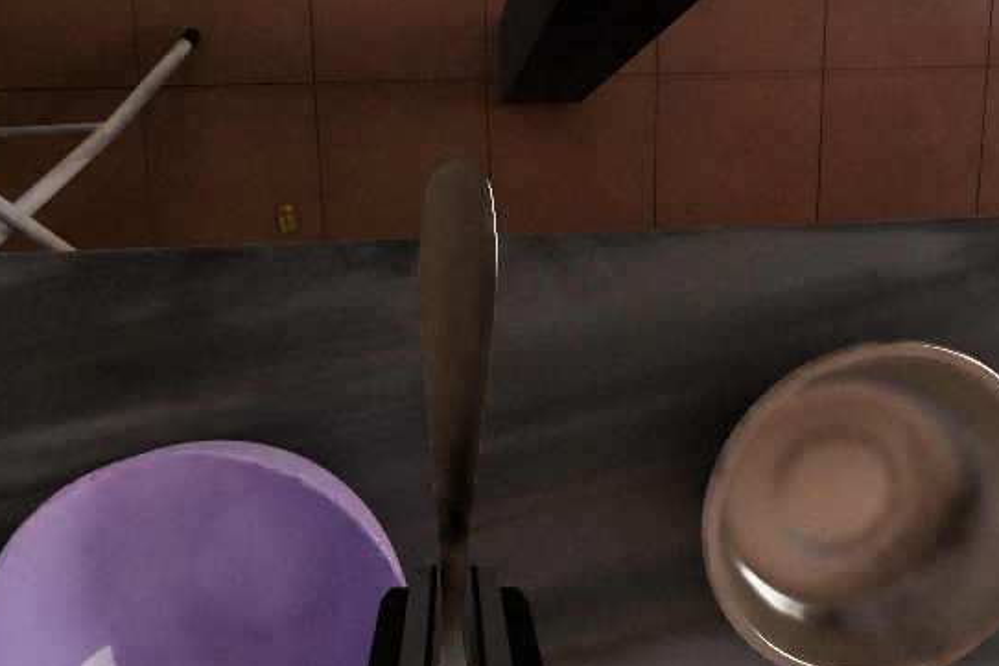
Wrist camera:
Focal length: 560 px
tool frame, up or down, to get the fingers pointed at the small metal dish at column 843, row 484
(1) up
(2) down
2
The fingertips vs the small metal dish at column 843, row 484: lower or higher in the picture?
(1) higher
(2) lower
2
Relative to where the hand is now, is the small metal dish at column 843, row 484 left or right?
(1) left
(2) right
2
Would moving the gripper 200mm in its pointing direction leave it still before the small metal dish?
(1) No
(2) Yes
1
